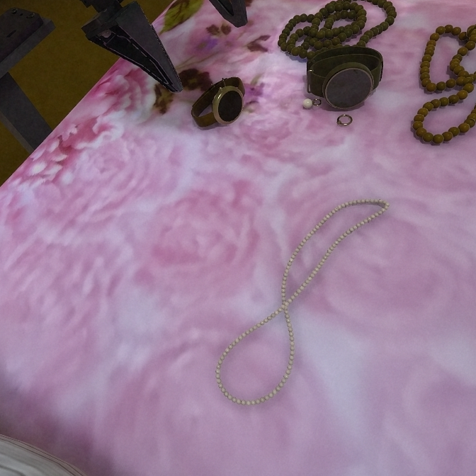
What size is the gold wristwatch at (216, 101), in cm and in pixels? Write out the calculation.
Actual size ≈ 4.9 cm
Opposite edges: (192, 104), (243, 99)
Size in the image = sqrt((243 - 192)^2 + (104 - 99)^2) = 51 px
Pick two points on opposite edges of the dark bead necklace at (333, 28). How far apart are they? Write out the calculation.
Actual size ≈ 11.5 cm
Opposite edges: (281, 49), (393, 6)
Size in the image = sqrt((393 - 281)^2 + (49 - 6)^2) = 120 px
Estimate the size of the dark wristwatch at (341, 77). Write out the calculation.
Actual size ≈ 6.2 cm
Opposite edges: (306, 77), (381, 77)
Size in the image = 381 - 306 = 75 px
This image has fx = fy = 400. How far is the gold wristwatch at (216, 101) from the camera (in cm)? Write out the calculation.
Distance from the camera = focal length * actual size / size in the image = 400 * 4.9 / 51 = 38.4 cm
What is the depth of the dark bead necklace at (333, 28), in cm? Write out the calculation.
Distance from the camera = focal length * actual size / size in the image = 400 * 11.5 / 120 = 38.3 cm
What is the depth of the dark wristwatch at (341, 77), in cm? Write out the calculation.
Distance from the camera = focal length * actual size / size in the image = 400 * 6.2 / 75 = 33.1 cm
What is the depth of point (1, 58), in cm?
50.3
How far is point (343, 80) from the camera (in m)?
0.332
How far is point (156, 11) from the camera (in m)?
1.591
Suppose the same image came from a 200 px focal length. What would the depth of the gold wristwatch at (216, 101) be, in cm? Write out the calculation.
Distance from the camera = focal length * actual size / size in the image = 200 * 4.9 / 51 = 19.2 cm
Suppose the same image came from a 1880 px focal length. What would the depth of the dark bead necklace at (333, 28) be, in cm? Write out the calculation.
Distance from the camera = focal length * actual size / size in the image = 1880 * 11.5 / 120 = 180.2 cm
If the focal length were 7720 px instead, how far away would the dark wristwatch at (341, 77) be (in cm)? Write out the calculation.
Distance from the camera = focal length * actual size / size in the image = 7720 * 6.2 / 75 = 638.2 cm
